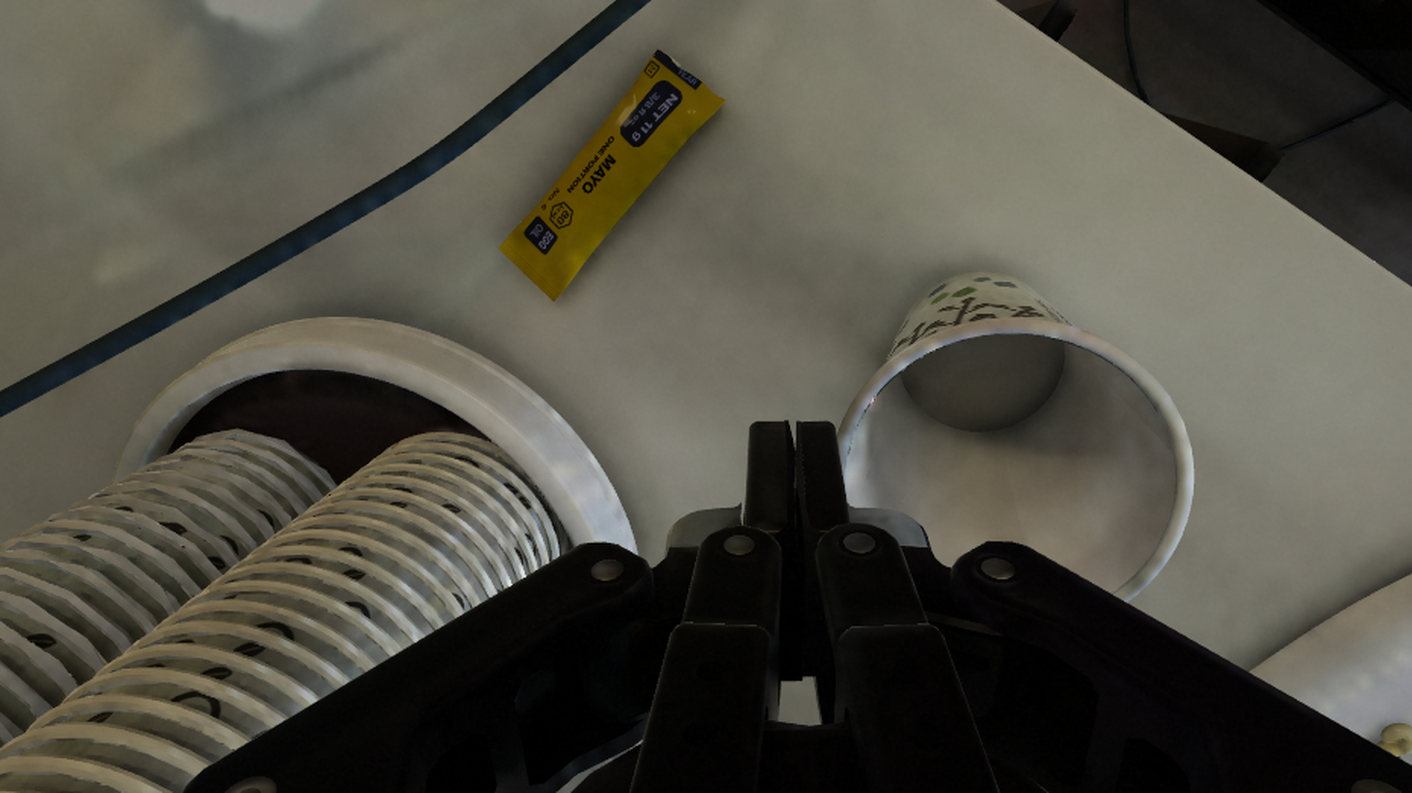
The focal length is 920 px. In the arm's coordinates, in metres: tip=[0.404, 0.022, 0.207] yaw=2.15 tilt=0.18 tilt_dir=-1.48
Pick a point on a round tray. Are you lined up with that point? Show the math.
Round tray: pixel (348, 393)
Going straight down, the gripper lands at: (854, 263)
Offset right in the image ≈ -0.192 m
Offset up in the image ≈ -0.052 m
Image right, in the arm's axes = (cos(yaw), sin(yaw)) = (cos(2.15), sin(2.15)) = (-0.547, 0.837)
Image up, in the arm's axes = (-sin(yaw), cos(yaw)) = (-0.837, -0.547)
Move = offset right × image right + offset up × image up = -0.192 × (-0.547, 0.837) + (-0.052) × (-0.837, -0.547) = (0.149, -0.132) m
Goal = tip + move = (0.404, 0.022) + (0.149, -0.132) = (0.553, -0.110) m
Distance to move = √(0.149² + (-0.132)²) = 0.199 m
Lined up (within 0.02 m)? 0.199 ≥ 0.02, so no
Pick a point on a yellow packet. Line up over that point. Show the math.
Yellow packet: pixel (649, 141)
Going straight down, the gripper lands at: (854, 263)
Offset right in the image ≈ -0.072 m
Offset up in the image ≈ 0.043 m
Image right, in the arm's axes = (cos(yaw), sin(yaw)) = (cos(2.15), sin(2.15)) = (-0.547, 0.837)
Image up, in the arm's axes = (-sin(yaw), cos(yaw)) = (-0.837, -0.547)
Move = offset right × image right + offset up × image up = -0.072 × (-0.547, 0.837) + 0.043 × (-0.837, -0.547) = (0.003, -0.084) m
Goal = tip + move = (0.404, 0.022) + (0.003, -0.084) = (0.407, -0.062) m
Distance to move = √(0.003² + (-0.084)²) = 0.084 m
Lined up to begin with (within 0.02 m)? 0.084 ≥ 0.02, so no
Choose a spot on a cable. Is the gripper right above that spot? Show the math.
Cable: pixel (630, 6)
Going straight down, the gripper lands at: (854, 263)
Offset right in the image ≈ -0.062 m
Offset up in the image ≈ 0.086 m
Image right, in the arm's axes = (cos(yaw), sin(yaw)) = (cos(2.15), sin(2.15)) = (-0.547, 0.837)
Image up, in the arm's axes = (-sin(yaw), cos(yaw)) = (-0.837, -0.547)
Move = offset right × image right + offset up × image up = -0.062 × (-0.547, 0.837) + 0.086 × (-0.837, -0.547) = (-0.038, -0.099) m
Goal = tip + move = (0.404, 0.022) + (-0.038, -0.099) = (0.366, -0.077) m
Distance to move = √((-0.038)² + (-0.099)²) = 0.106 m
Lined up (within 0.02 m)? 0.106 ≥ 0.02, so no
